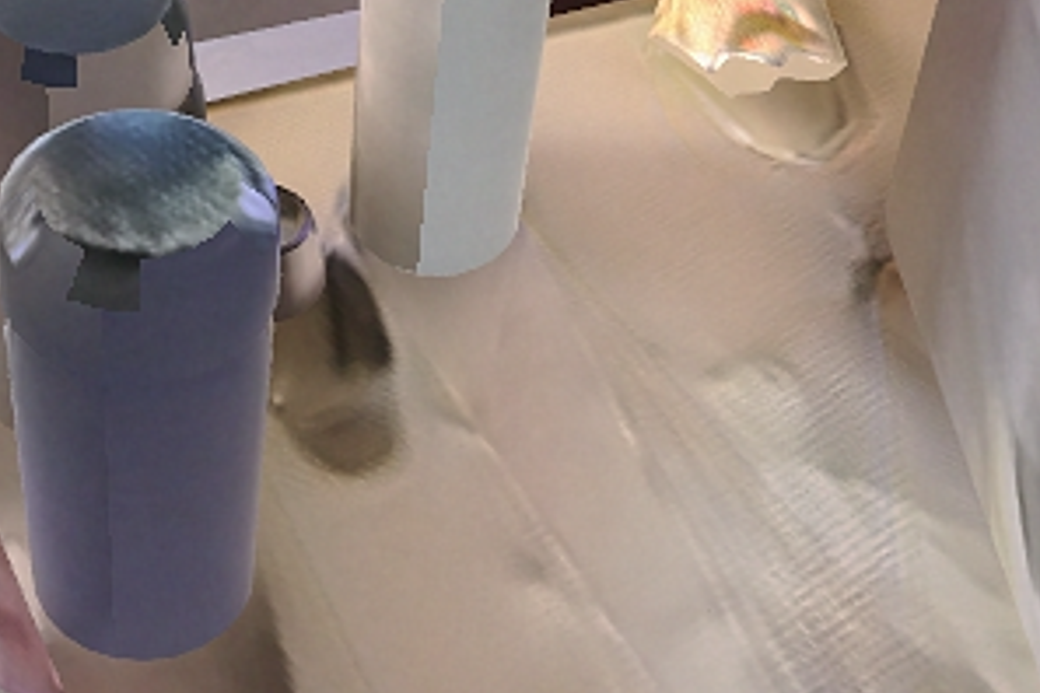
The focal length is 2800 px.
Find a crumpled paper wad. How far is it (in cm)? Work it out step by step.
Pixel: (789, 22)
Opposite edges: (658, 1), (839, 71)
Apparent span = sqrt((839 - 658)^2 + (71 - 1)^2) = 194 px
Actual span: about 7.9 cm
Depth = focal length * actual span / apparent span = 2800 * 7.9 / 194 = 114.0 cm
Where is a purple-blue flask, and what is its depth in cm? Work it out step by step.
Pixel: (159, 512)
Opposite edges: (11, 385), (269, 385)
Apparent span = 269 - 11 = 258 px
Actual span: about 7.9 cm
Depth = focal length * actual span / apparent span = 2800 * 7.9 / 258 = 85.7 cm
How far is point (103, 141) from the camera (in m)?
0.820
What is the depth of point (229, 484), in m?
0.875
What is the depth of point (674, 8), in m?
1.122
